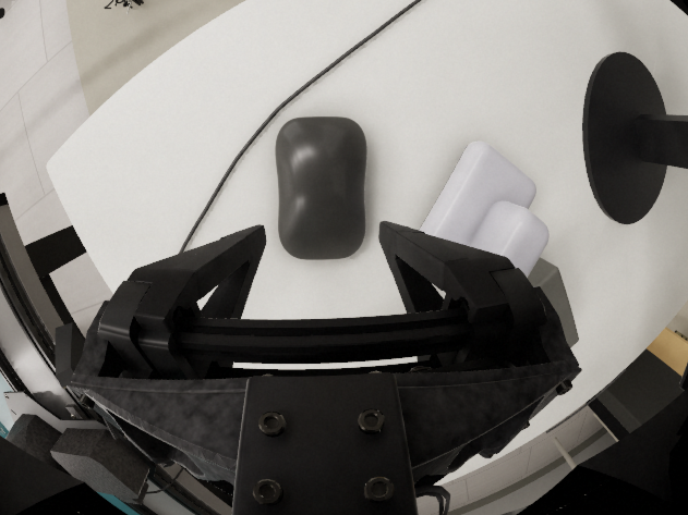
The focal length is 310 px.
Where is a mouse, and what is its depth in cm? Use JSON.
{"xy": [334, 164], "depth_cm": 19.4}
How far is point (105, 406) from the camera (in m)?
0.056
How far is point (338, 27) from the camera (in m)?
0.207
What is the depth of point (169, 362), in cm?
8.0
